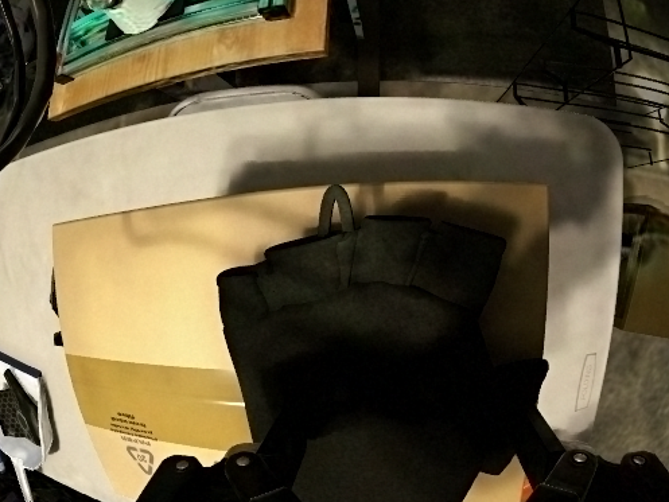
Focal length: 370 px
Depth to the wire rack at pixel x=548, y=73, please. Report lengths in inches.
24.2 inches
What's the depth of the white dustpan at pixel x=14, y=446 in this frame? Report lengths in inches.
19.3 inches
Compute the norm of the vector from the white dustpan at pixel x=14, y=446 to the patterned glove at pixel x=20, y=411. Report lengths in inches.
4.3 inches
